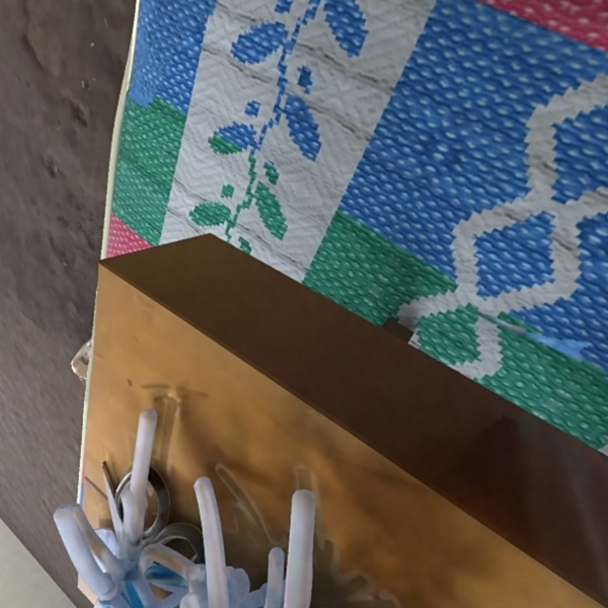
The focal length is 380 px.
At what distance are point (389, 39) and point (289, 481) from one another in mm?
321

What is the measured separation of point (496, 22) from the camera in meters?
0.263

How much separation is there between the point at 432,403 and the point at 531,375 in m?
0.246

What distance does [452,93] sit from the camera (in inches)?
11.32

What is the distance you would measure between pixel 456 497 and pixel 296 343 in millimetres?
69

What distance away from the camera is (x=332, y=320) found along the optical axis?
0.536ft

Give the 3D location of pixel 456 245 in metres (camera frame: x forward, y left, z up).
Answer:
(0.322, -0.127, 0.049)

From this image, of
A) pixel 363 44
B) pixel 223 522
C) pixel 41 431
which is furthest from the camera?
pixel 41 431

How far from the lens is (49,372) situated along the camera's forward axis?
1283 millimetres

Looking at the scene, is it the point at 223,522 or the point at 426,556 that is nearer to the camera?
the point at 426,556

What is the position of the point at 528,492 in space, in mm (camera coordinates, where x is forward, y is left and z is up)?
(116, -67, -56)

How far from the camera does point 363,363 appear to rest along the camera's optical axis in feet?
0.473

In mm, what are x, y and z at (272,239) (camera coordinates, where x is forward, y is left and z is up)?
(404, 36, 69)

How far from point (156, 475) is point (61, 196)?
39.34 inches

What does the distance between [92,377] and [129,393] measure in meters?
0.026

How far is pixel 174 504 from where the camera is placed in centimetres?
17.8

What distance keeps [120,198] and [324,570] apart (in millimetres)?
502

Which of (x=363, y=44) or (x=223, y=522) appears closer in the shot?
(x=223, y=522)

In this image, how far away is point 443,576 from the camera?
0.114 m

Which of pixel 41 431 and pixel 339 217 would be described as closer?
pixel 339 217

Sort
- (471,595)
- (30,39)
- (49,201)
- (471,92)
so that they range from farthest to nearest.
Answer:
(49,201) > (30,39) > (471,92) > (471,595)

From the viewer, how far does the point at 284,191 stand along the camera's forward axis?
0.379 m

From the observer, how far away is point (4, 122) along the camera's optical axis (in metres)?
0.946
